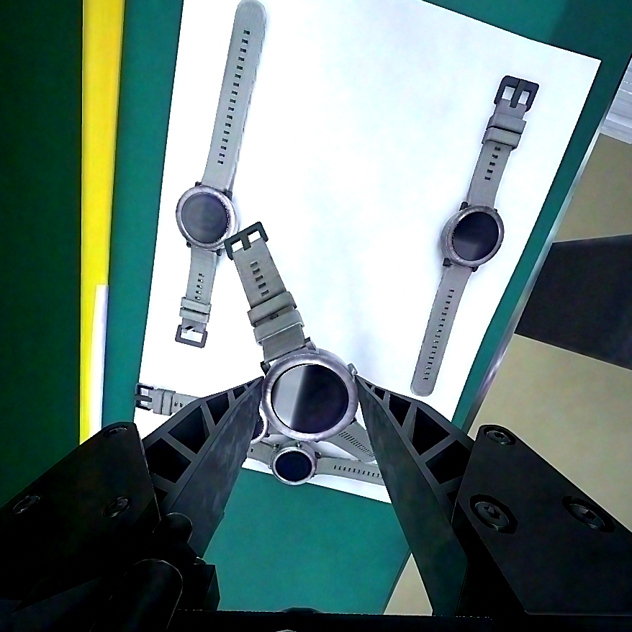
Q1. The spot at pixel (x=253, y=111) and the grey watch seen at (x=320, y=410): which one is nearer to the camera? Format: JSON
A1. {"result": "grey watch seen at (x=320, y=410)"}

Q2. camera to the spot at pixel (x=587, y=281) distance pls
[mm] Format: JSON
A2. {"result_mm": 254}

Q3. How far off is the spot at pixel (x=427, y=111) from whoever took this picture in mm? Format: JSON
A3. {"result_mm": 191}

